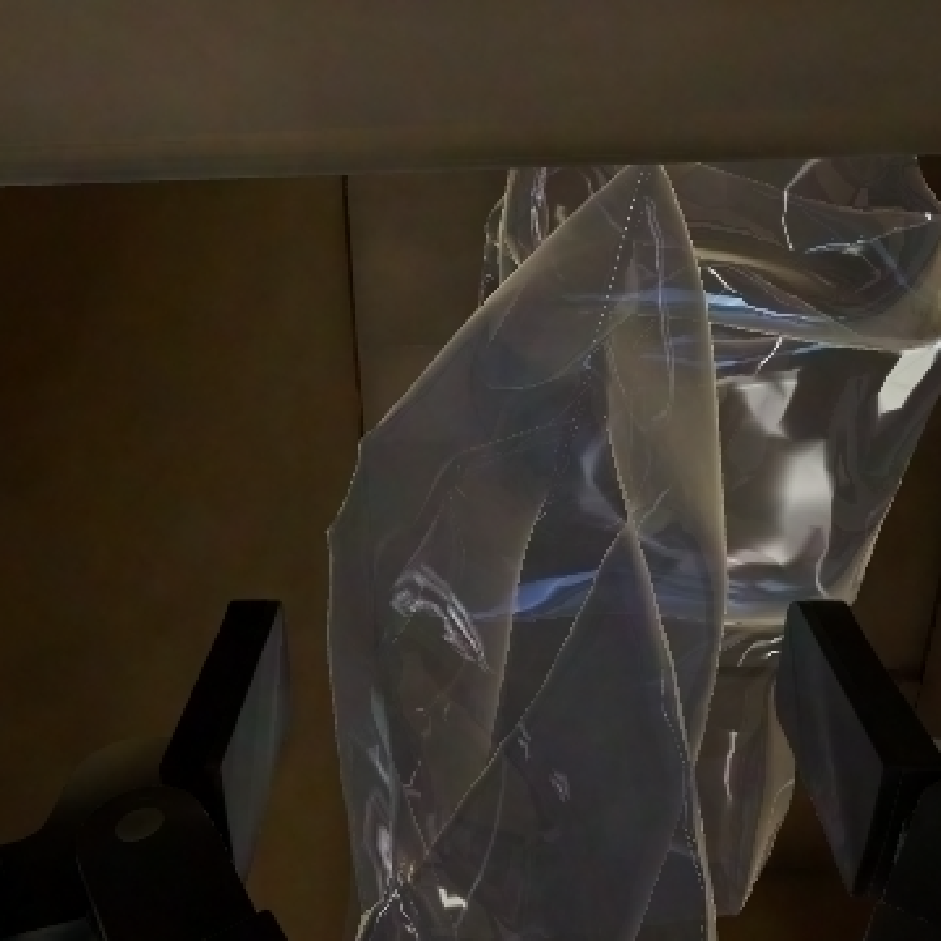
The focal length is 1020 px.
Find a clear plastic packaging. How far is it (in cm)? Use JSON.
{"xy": [503, 607], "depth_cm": 13.0}
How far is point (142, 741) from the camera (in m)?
0.123
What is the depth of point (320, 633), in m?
0.303
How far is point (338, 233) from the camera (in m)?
0.307
